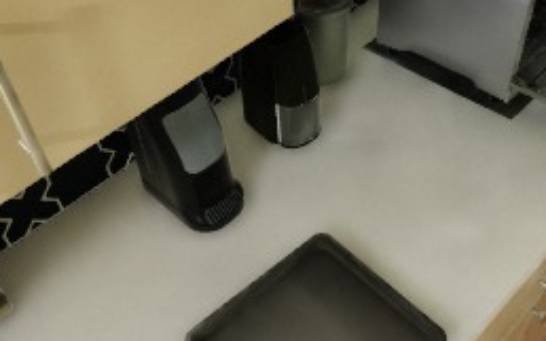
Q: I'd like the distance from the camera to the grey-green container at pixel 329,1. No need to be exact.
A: 46 inches.
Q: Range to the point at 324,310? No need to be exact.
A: 37 inches.
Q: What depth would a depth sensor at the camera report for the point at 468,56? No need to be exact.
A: 46 inches.
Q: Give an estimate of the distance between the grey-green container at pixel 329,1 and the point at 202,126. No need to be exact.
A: 16 inches.
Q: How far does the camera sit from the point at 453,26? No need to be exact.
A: 45 inches.
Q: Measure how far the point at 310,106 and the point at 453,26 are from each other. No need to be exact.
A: 12 inches.
